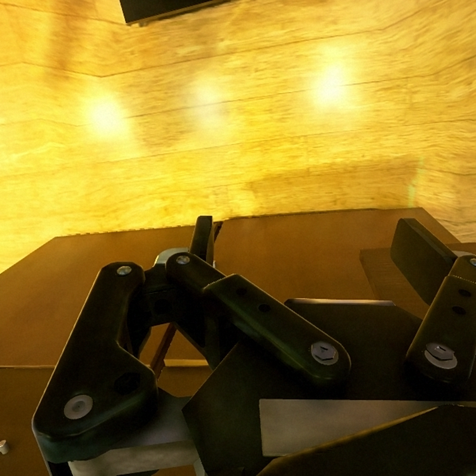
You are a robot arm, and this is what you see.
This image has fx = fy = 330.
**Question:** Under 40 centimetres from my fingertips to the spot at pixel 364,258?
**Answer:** yes

